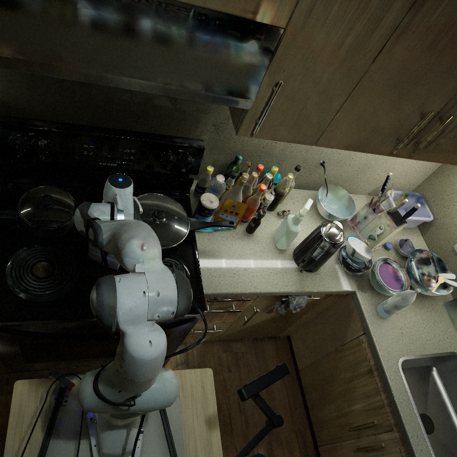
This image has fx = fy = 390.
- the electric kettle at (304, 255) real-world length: 0.27 metres
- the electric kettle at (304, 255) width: 0.14 metres
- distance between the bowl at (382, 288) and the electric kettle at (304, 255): 0.42 metres
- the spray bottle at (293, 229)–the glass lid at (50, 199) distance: 1.00 metres
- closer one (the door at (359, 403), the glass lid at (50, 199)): The glass lid
